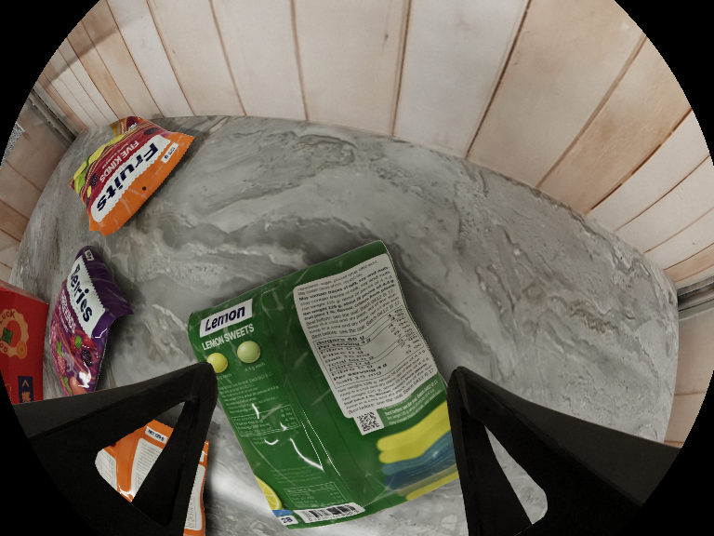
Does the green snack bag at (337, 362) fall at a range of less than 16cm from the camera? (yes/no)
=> yes
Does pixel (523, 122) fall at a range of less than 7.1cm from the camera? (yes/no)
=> no
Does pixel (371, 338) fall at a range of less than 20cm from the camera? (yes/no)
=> yes
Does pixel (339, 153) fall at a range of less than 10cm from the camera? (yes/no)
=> no
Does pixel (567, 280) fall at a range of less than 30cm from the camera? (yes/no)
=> yes
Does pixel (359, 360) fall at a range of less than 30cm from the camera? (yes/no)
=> yes
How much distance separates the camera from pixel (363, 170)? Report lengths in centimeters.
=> 18.0
